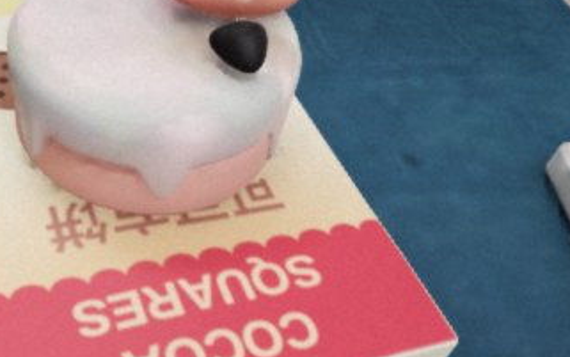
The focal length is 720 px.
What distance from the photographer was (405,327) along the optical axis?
6.19 inches

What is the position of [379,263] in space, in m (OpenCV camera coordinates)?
(0.020, 0.019, 0.168)

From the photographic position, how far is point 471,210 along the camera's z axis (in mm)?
262

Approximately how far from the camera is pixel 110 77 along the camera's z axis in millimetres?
140

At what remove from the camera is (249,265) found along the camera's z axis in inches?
6.20

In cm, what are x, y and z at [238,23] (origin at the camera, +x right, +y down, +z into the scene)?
(-1.0, -3.1, 14.6)

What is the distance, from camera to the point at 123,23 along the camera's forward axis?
0.152m

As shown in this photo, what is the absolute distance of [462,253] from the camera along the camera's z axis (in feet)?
0.808

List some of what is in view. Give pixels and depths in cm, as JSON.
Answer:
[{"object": "toy cake", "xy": [169, 89], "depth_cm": 14.2}]

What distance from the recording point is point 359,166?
0.866ft

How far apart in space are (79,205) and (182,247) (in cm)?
2.5

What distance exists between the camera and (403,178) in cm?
26.5
